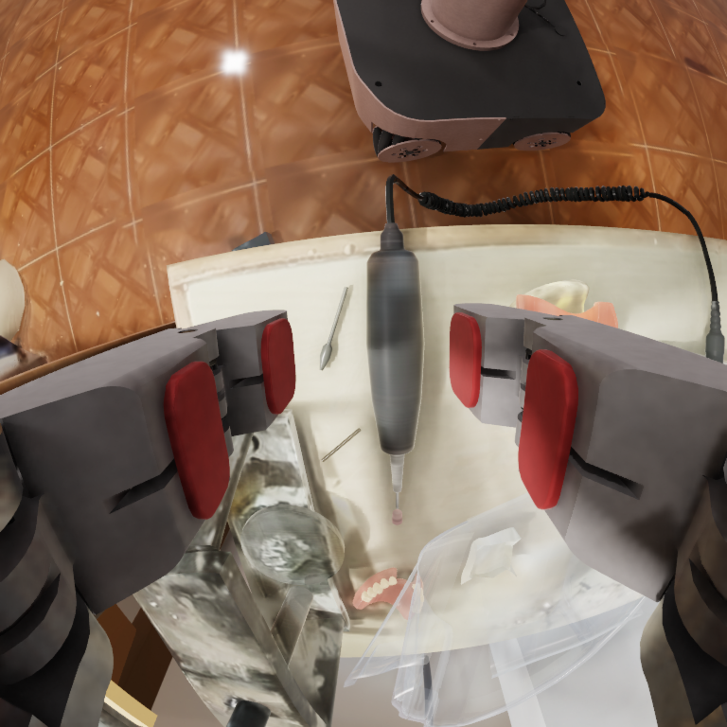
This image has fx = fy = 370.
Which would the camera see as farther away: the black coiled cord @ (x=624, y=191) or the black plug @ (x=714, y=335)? The black coiled cord.
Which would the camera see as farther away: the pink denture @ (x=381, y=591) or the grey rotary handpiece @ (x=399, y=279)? The pink denture.
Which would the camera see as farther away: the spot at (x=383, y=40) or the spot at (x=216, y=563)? The spot at (x=383, y=40).
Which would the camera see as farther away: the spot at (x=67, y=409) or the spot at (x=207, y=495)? The spot at (x=207, y=495).
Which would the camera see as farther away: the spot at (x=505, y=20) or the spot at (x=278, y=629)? The spot at (x=505, y=20).
